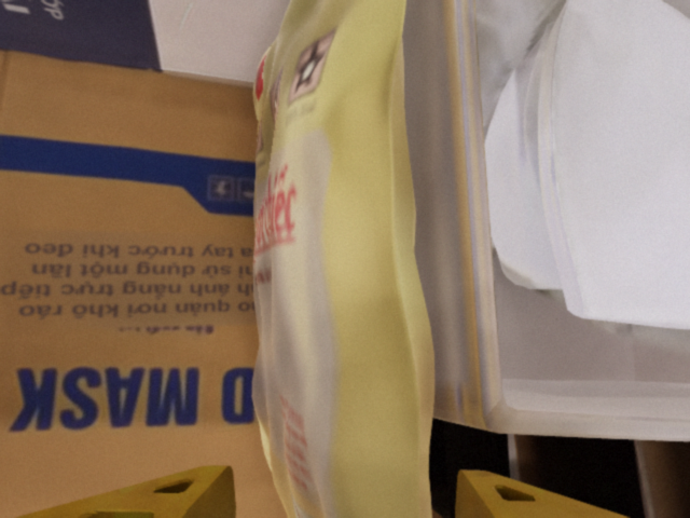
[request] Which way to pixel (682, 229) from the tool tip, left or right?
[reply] Right
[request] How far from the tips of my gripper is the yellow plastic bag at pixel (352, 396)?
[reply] About 1.8 centimetres
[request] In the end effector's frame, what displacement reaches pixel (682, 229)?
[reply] Right by 10.9 centimetres, up by 3.7 centimetres and forward by 7.4 centimetres
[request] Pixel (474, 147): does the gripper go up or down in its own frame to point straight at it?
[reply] Up
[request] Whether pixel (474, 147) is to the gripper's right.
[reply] Yes
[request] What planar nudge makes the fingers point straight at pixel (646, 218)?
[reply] Right by 9.4 centimetres and up by 4.1 centimetres
